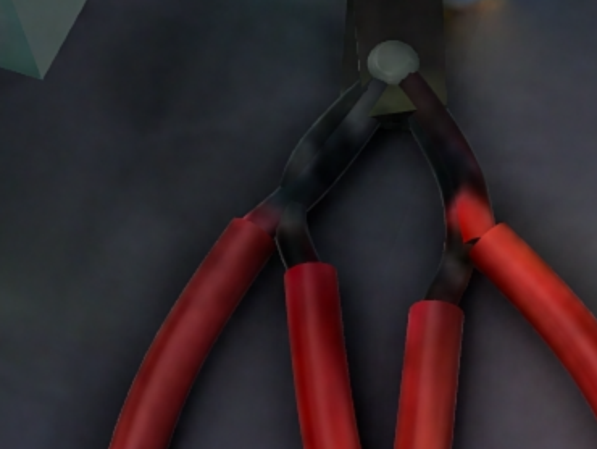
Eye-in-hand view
the point at 210,204 depth value: 193 millimetres.
real distance the point at 21,423 to the point at 210,204: 41 millimetres.
range to the point at 291,393: 179 millimetres.
direct distance the point at 396,247–the point at 465,84: 30 millimetres.
spatial distance the point at 463,165 to the point at 213,94: 41 millimetres.
